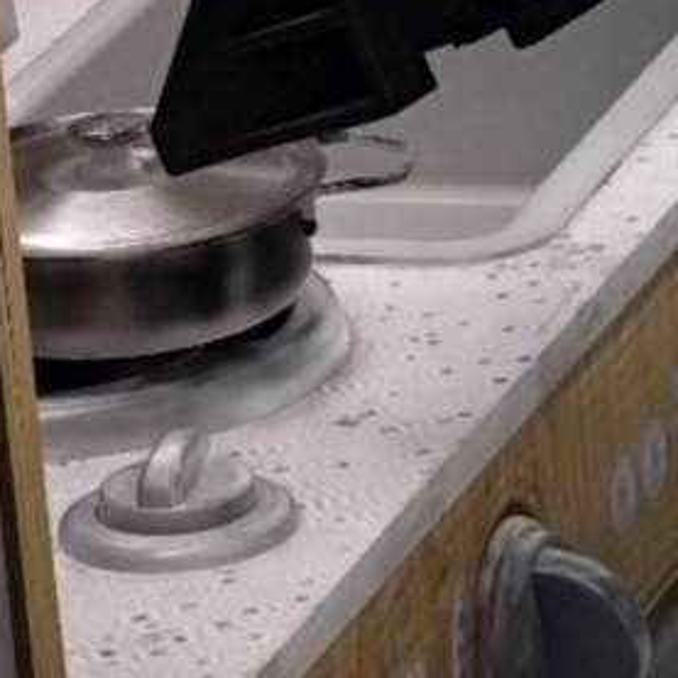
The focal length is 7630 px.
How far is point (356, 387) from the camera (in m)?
1.782
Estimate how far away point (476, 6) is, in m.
1.674
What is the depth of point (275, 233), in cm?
176.8
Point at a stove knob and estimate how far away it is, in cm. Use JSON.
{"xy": [179, 502], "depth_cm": 168.8}
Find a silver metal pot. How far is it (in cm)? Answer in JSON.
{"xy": [121, 287], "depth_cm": 175.1}
